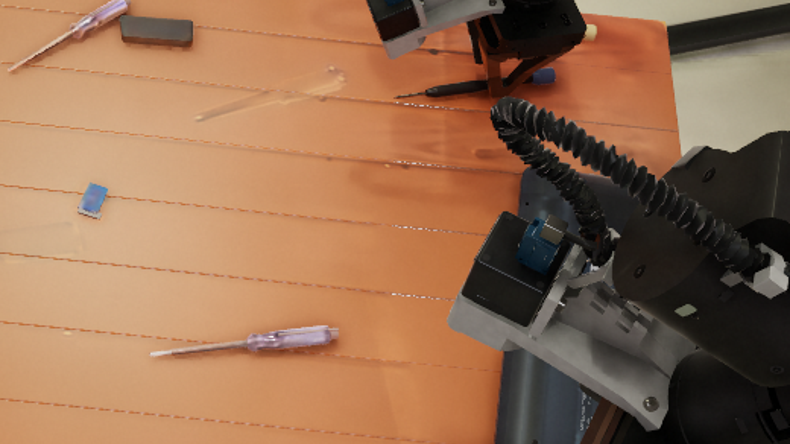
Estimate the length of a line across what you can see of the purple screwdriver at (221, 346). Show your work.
Physical span ≈ 13.1 cm
Endpoints: (149, 355), (338, 332)
Span in pixels = sqrt((338 - 149)^2 + (355 - 332)^2) = 190 px
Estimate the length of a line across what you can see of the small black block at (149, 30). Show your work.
Physical span ≈ 5.7 cm
Endpoints: (120, 28), (192, 34)
Span in pixels = sqrt((192 - 120)^2 + (34 - 28)^2) = 72 px
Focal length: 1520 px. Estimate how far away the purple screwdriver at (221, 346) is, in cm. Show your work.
Depth = focal length * physical span / span in pixels = 1520 * 13.1 / 190 = 104.8 cm
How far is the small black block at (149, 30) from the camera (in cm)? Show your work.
Depth = focal length * physical span / span in pixels = 1520 * 5.7 / 72 = 120.3 cm
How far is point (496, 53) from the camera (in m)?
1.097
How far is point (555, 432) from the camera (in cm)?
100.0
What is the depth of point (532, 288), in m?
0.561
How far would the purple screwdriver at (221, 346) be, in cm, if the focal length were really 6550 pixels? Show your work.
Depth = focal length * physical span / span in pixels = 6550 * 13.1 / 190 = 451.6 cm
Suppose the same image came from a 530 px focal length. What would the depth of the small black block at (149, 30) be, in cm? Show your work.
Depth = focal length * physical span / span in pixels = 530 * 5.7 / 72 = 42.0 cm
